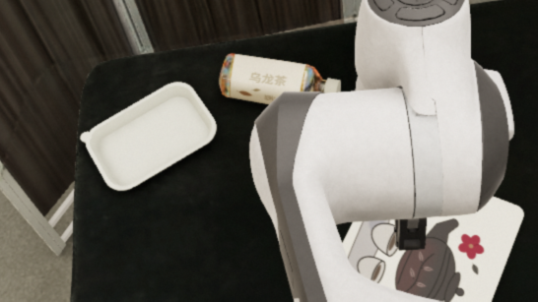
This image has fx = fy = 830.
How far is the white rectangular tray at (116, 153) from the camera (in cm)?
128.5
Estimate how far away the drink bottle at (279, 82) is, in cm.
127.6
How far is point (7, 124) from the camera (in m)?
1.69
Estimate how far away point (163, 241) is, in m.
1.22
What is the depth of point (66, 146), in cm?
190.3
